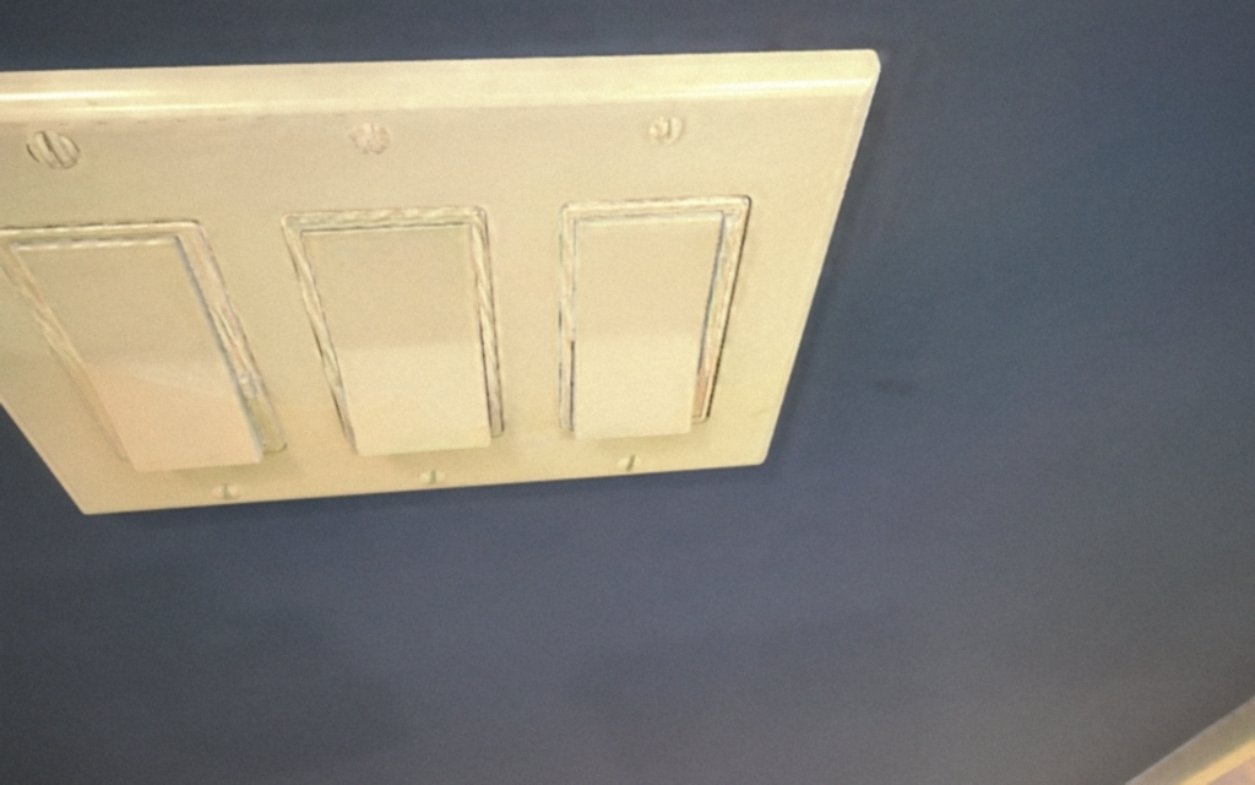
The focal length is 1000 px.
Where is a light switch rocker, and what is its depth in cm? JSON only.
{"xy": [655, 385], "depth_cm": 20.8}
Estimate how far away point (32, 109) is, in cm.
14.4
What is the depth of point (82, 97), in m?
0.145
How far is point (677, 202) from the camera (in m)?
0.172
